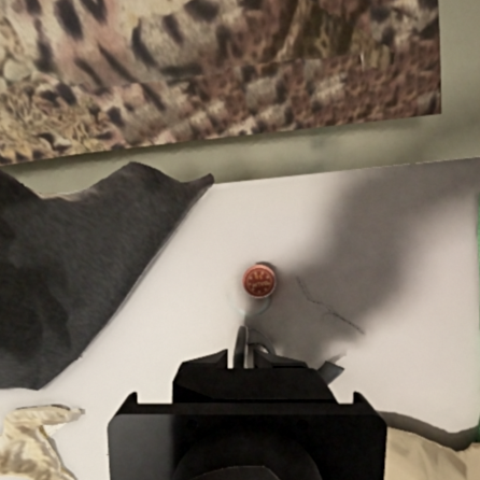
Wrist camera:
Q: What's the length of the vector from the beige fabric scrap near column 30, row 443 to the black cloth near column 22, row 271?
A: about 17.5 cm
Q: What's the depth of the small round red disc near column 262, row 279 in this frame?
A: about 18.7 cm
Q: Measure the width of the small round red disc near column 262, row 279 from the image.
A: about 2.9 cm
